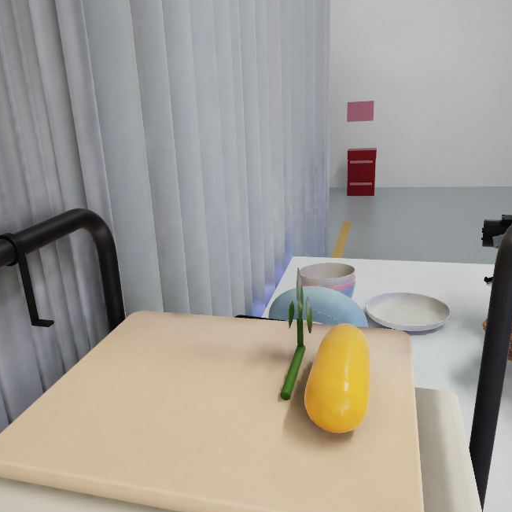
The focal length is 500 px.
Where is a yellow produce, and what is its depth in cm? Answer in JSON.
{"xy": [345, 382], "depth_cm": 31.4}
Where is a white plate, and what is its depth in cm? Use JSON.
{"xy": [405, 314], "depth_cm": 123.2}
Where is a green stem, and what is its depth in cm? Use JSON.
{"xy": [294, 366], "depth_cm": 39.3}
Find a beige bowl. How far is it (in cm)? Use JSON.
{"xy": [323, 270], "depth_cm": 134.2}
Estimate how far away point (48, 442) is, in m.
0.336
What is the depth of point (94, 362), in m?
0.432
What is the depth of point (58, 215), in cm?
43.9
